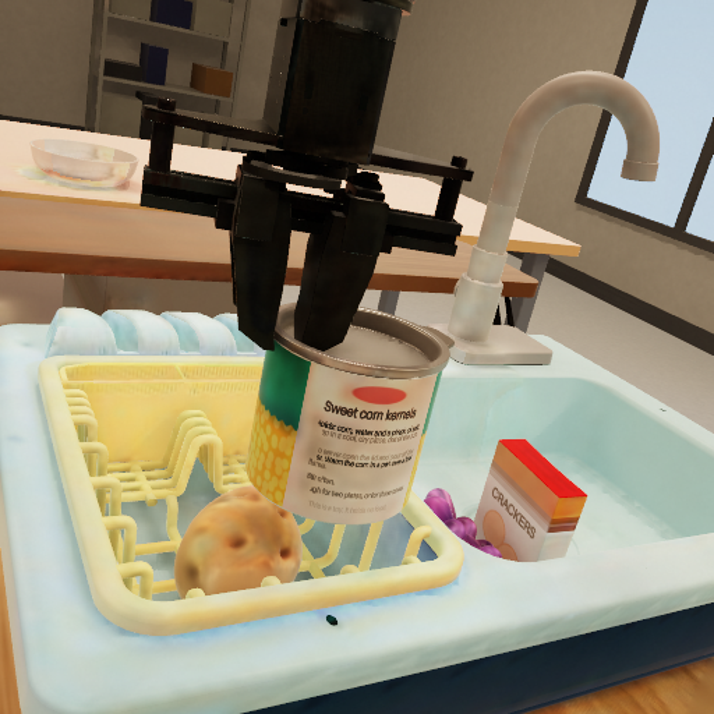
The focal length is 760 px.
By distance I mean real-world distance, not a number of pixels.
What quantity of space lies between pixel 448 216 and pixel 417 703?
17.4 centimetres

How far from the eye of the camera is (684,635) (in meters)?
0.35

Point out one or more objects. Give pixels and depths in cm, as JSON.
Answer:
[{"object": "yellow dish rack", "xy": [170, 416], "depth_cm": 36.1}, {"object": "gray faucet", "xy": [467, 308], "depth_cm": 49.0}, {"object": "white bowl", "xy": [66, 152], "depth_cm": 126.3}, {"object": "can", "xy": [352, 477], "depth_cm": 24.1}]

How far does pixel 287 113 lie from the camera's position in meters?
0.21

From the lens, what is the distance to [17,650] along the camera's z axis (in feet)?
0.69

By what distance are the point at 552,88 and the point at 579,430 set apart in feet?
0.72

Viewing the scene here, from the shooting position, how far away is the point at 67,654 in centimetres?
20.4

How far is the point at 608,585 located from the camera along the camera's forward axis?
28.7 cm

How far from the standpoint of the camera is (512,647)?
25.7 cm

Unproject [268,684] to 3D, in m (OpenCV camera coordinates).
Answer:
(-0.025, 0.092, 0.213)

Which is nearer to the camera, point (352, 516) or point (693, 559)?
point (352, 516)

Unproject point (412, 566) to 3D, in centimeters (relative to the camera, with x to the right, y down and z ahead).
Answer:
(1.9, 7.2, 26.0)

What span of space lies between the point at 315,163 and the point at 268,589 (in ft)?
0.43

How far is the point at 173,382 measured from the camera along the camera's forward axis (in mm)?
356

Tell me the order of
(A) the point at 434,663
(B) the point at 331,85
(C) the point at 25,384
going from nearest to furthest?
(B) the point at 331,85 → (A) the point at 434,663 → (C) the point at 25,384

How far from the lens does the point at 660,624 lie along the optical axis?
0.33 metres

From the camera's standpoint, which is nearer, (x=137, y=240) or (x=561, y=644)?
(x=561, y=644)

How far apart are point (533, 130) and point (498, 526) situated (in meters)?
0.24
